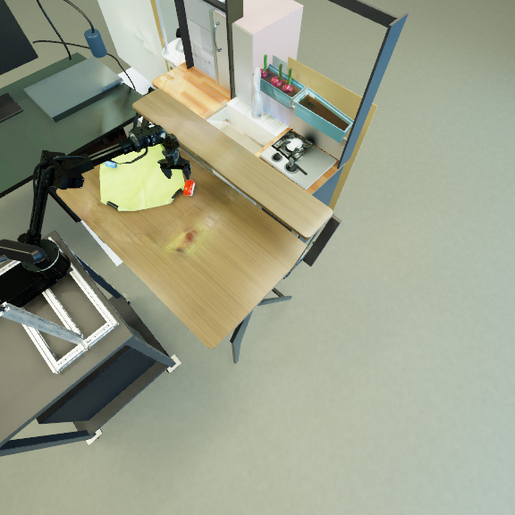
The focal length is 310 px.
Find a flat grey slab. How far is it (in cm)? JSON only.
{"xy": [78, 94], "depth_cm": 138.5}
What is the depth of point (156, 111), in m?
1.07
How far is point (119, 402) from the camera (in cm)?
130.5
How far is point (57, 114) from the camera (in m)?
1.34
